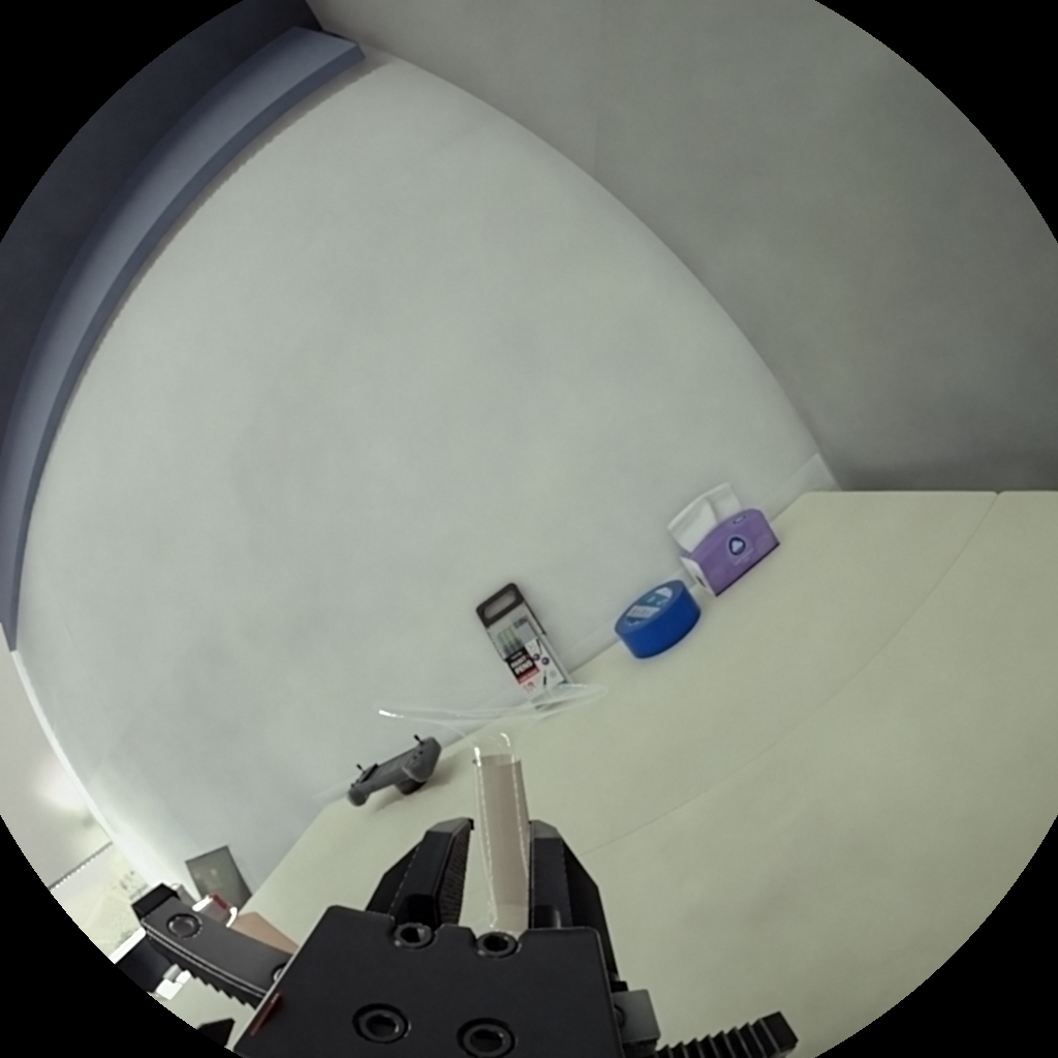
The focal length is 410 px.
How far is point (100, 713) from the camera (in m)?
0.87
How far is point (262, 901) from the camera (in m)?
0.39
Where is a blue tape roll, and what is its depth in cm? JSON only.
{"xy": [664, 614], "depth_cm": 49.7}
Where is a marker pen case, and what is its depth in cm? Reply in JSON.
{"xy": [534, 660], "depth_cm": 59.1}
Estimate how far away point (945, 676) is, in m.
0.15
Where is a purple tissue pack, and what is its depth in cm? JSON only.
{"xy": [719, 548], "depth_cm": 53.4}
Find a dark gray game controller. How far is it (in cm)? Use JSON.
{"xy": [378, 777], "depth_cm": 55.3}
